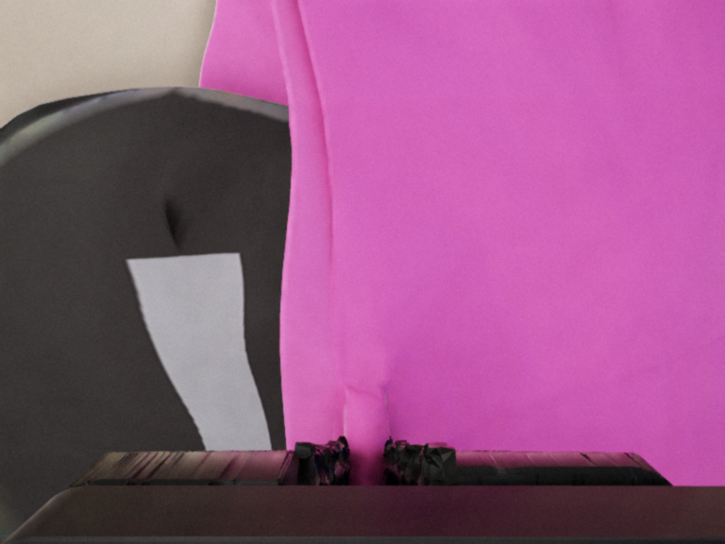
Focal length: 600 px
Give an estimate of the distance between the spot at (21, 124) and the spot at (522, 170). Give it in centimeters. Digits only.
14.8

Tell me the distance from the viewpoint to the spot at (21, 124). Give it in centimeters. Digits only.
18.1

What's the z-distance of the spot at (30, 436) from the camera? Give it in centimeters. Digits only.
19.2

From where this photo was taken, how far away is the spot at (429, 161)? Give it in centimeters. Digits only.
12.4

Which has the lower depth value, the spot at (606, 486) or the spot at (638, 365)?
spot at (606, 486)

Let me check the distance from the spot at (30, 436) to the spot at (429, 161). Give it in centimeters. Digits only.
15.8

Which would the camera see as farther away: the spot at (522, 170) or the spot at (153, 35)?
spot at (153, 35)

